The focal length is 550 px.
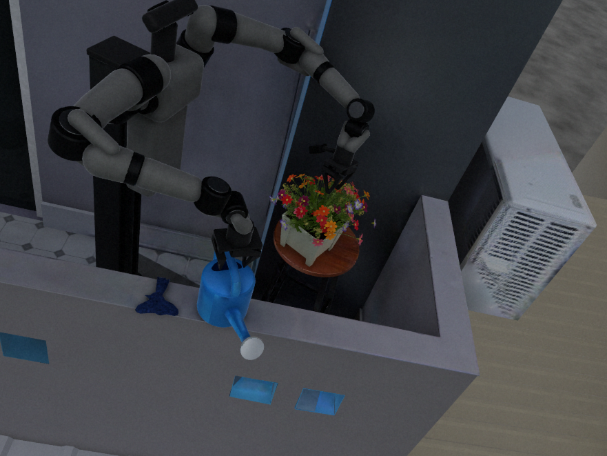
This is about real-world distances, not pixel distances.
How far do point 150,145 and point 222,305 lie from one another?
1.571 feet

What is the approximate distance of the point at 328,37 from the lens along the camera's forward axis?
5.293ft

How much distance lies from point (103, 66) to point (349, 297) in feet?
4.693

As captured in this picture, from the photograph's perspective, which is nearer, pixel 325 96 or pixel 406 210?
pixel 325 96

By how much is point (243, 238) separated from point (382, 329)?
52.8 centimetres

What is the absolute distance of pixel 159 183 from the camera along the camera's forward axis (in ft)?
3.506

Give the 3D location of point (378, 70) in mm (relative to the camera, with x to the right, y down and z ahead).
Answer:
(230, -482, 1672)

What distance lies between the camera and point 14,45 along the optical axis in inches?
79.08

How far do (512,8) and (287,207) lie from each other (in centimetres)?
85.2

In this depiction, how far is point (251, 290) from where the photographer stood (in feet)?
4.399

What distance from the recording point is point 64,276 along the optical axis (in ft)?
4.563

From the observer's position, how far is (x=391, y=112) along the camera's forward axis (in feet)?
5.807

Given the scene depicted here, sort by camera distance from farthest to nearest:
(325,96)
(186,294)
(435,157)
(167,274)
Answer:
(167,274), (435,157), (325,96), (186,294)

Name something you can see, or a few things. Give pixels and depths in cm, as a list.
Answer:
- potted flowers [320,222]: 162.3 cm
- dark blue cloth [156,304]: 138.8 cm
- blue watering can [229,296]: 130.6 cm

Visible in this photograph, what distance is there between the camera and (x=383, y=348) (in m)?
1.467

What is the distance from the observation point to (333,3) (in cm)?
154.5

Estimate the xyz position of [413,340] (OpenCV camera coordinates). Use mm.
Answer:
(303, 311, 1511)

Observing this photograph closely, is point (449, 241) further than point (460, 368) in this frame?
Yes
